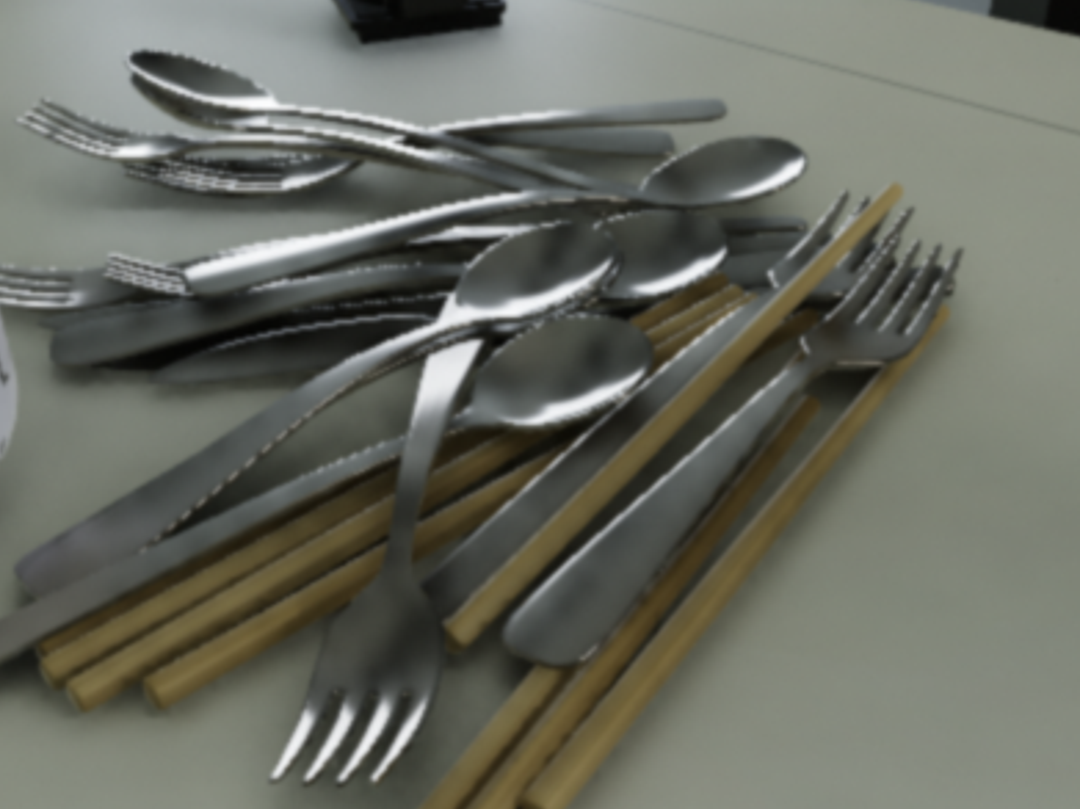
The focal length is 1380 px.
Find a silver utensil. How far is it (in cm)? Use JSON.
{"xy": [169, 324], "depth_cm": 35.9}
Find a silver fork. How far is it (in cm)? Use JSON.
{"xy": [385, 650], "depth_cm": 26.1}
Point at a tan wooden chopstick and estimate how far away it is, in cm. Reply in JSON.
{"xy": [578, 520], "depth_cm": 28.6}
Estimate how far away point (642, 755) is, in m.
0.245
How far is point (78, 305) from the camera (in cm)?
38.4
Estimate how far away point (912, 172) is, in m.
0.439
